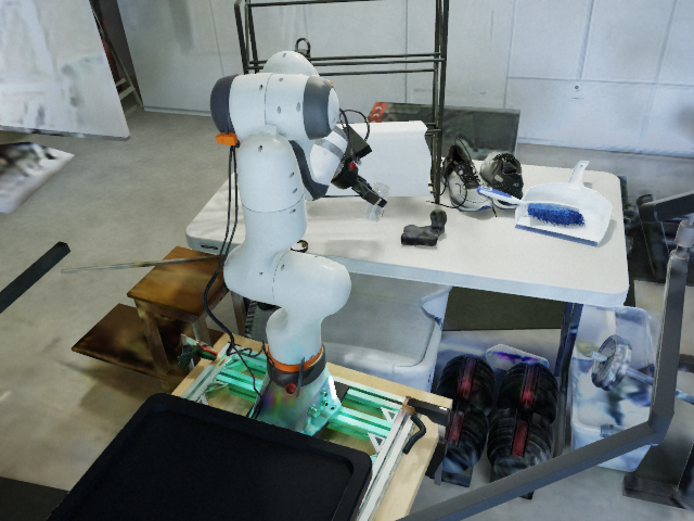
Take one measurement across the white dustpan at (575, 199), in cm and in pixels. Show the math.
Physical size ≈ 23.6 cm
Endpoints: (528, 189), (612, 208)
Size in the image = √((612 − 528)² + (208 − 189)²) = 86 px
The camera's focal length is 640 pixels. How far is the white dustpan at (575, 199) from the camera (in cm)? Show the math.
Depth = focal length × physical size / size in the image = 640 × 23.6 / 86 = 175.6 cm
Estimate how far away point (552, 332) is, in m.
2.68
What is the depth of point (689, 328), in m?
2.66
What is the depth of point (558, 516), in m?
2.03
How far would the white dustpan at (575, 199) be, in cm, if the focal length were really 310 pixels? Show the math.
Depth = focal length × physical size / size in the image = 310 × 23.6 / 86 = 85.1 cm
